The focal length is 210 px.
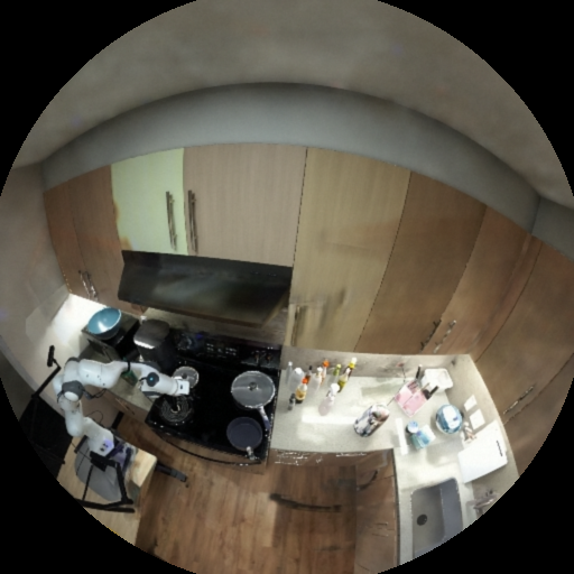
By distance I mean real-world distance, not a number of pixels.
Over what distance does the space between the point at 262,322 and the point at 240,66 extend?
0.73m

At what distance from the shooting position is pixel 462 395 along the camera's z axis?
1023 millimetres

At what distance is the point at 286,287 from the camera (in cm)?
71.3

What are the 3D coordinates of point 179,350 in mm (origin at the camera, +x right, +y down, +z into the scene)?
(-758, 448, 1286)

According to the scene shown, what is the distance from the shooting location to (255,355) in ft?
3.90

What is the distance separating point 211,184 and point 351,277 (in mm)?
550

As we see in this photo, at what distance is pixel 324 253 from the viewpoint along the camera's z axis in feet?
2.13

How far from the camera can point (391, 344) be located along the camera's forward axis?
83.6cm

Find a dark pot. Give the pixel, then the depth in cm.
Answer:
[243,434], 93.1 cm

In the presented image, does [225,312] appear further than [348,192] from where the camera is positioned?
Yes

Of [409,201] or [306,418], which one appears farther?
[306,418]

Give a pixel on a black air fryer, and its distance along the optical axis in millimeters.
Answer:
(149, 335), 1161 millimeters

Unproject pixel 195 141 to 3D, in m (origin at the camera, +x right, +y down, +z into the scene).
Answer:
(-0.286, -0.455, 0.493)

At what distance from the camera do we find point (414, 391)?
1.15m

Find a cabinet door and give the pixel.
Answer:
[246,188]

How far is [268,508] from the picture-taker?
1026 millimetres

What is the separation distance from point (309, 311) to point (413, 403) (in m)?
1.08

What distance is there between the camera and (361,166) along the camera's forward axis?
493 mm

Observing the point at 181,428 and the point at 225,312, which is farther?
the point at 181,428

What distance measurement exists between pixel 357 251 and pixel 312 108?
1.528 feet
